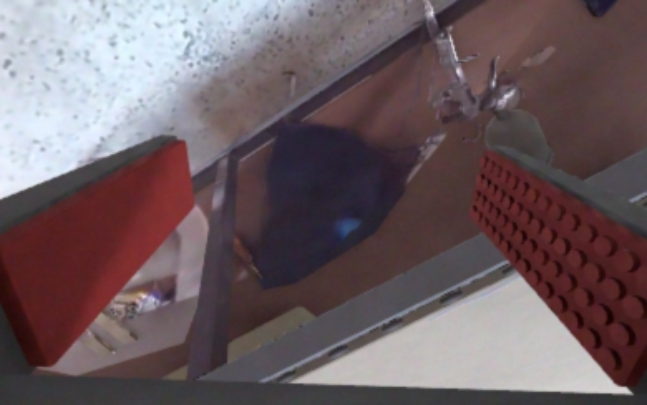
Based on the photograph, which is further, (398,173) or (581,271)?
(398,173)

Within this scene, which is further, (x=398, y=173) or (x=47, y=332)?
(x=398, y=173)

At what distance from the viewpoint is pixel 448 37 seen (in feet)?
1.59

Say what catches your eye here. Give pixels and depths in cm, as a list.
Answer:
- dark blue cloth [306, 191]: 64.2 cm

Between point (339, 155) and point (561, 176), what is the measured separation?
0.55m

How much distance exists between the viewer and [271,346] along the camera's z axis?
0.26 m

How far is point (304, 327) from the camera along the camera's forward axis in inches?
10.14

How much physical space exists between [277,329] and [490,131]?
70.5cm

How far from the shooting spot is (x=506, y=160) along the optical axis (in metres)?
0.08

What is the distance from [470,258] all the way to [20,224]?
0.758ft

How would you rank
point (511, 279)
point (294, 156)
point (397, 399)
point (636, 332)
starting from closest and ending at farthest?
point (397, 399), point (636, 332), point (511, 279), point (294, 156)

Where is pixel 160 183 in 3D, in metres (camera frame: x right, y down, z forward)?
(-0.040, -0.005, 0.078)

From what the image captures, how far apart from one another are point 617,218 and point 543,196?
0.01m

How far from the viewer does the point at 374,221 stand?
73.5cm

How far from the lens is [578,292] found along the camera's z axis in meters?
0.06

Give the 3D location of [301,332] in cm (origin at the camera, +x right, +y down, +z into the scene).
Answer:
(-1.7, 10.1, 25.6)

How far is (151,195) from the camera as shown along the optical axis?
75 millimetres

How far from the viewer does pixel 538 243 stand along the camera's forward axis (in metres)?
0.07
